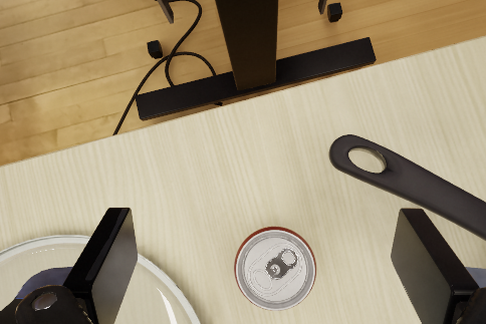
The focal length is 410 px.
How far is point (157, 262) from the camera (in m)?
0.38
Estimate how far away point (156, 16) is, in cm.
118.9
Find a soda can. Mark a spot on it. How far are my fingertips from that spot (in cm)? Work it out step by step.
Where the fingertips would meet: pixel (261, 211), depth: about 14.5 cm
Soda can: pixel (281, 259), depth: about 27.6 cm
Ahead = object depth - fingertip depth = 27.6 - 14.5 = 13.1 cm
Right of the fingertips: about 1.9 cm
Down from the fingertips: about 4.7 cm
Total distance = sqrt(ahead^2 + right^2 + down^2) = sqrt(13.1^2 + 1.9^2 + 4.7^2) = 14.0 cm
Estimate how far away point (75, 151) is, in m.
0.40
